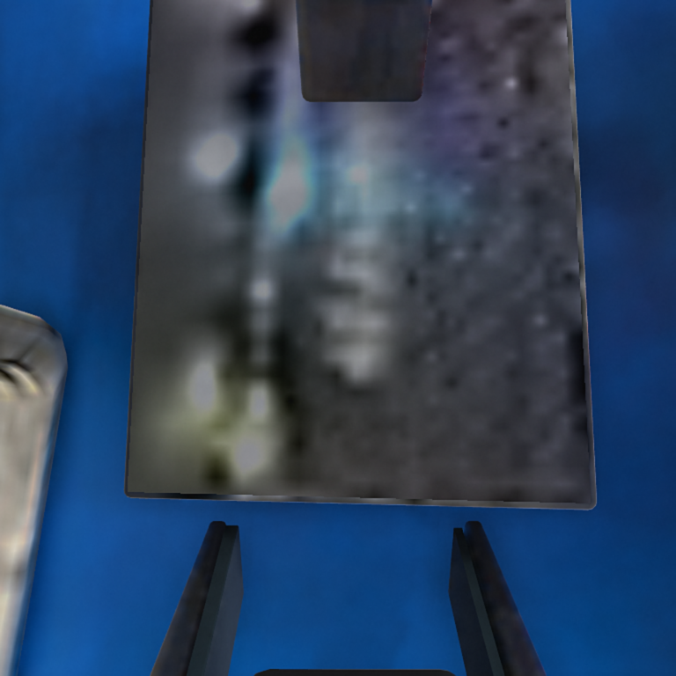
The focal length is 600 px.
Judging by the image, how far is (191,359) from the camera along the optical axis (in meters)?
0.136

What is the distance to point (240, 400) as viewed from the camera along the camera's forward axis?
0.133 meters

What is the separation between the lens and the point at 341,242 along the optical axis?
5.30 inches

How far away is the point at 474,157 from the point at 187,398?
0.083 m

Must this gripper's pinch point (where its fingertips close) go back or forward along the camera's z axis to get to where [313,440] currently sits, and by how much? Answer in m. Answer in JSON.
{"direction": "back", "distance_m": 0.020}

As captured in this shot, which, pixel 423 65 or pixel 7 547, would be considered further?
pixel 7 547

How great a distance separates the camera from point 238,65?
0.145 m

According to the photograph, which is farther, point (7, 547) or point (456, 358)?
point (7, 547)

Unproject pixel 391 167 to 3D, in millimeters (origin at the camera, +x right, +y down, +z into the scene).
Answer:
(12, -38, 135)

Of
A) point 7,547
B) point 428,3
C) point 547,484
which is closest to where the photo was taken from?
point 428,3

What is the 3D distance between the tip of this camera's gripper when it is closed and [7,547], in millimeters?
107

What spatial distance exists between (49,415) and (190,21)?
0.122 meters

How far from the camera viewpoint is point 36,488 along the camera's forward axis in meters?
0.186

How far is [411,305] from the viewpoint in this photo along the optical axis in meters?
0.130

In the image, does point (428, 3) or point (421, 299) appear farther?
point (421, 299)

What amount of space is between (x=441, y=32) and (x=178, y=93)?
6.4 centimetres

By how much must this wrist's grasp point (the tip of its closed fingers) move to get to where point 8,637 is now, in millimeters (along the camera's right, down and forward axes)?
(-100, 35, 31)

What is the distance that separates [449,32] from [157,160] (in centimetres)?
7.4

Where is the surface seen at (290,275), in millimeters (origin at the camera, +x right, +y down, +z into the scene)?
(-11, -14, 135)

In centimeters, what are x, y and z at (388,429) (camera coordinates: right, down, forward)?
(1.1, 1.9, 12.7)

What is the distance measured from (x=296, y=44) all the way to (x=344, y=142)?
0.028m

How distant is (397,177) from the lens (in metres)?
0.135

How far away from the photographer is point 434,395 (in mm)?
127

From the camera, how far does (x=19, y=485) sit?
18.4cm

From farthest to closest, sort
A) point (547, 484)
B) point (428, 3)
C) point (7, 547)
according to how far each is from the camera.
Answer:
point (7, 547)
point (547, 484)
point (428, 3)

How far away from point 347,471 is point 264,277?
0.047 m

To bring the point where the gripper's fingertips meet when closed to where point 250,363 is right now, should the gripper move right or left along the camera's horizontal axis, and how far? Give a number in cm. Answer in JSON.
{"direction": "left", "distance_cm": 2.1}
